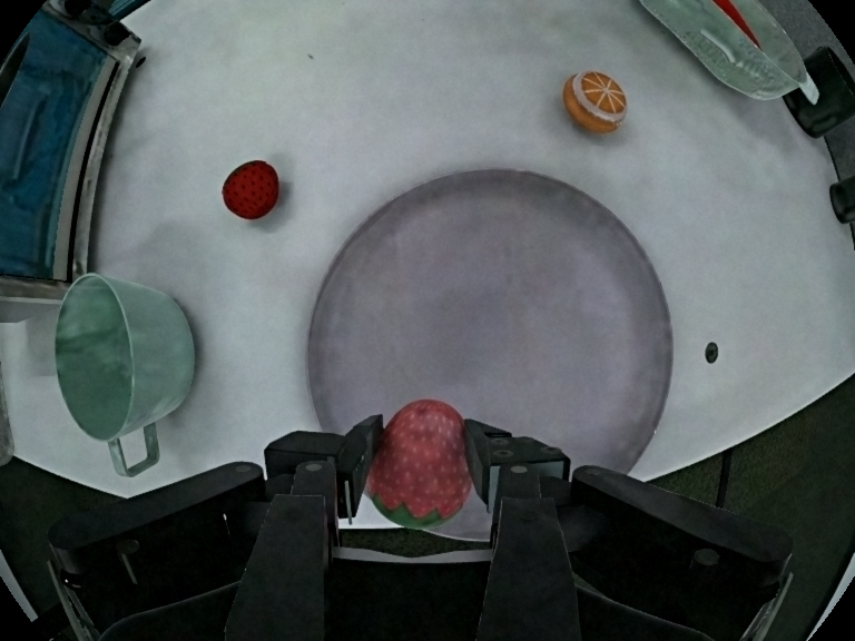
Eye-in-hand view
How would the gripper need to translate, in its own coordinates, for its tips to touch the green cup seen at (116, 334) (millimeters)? left 295 mm, up 40 mm, forward 72 mm
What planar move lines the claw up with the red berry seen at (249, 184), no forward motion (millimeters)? left 122 mm, up 148 mm
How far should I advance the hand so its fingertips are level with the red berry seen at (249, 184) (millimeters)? 44 mm
